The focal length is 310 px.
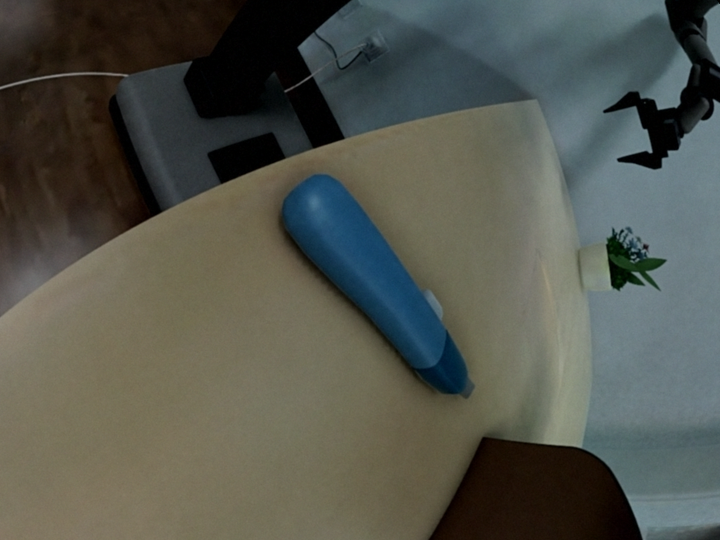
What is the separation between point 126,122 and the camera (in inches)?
19.90

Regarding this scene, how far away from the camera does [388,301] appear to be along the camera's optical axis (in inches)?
3.32

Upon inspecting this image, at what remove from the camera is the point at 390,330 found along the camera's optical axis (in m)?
0.09

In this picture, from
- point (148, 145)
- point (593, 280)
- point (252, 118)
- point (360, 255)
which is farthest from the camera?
point (252, 118)

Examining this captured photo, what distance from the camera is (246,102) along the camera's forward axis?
66.4cm

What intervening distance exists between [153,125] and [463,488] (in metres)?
0.77

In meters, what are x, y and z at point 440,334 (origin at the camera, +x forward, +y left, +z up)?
(0.101, -0.027, -0.022)

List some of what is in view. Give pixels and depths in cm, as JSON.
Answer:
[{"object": "potted plant", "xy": [616, 271], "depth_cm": 54.2}]

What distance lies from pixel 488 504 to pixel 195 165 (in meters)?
0.72

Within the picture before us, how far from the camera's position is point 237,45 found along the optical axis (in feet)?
1.53

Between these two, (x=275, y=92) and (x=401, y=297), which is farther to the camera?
(x=275, y=92)

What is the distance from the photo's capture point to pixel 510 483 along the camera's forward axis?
11.6 cm

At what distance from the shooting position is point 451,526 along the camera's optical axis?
109mm

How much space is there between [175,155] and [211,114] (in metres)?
0.14

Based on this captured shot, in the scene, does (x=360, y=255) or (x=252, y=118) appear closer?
(x=360, y=255)

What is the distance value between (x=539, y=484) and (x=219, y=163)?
2.436ft

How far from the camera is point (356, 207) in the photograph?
0.08m

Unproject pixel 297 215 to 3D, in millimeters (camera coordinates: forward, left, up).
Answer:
(71, 14, 13)
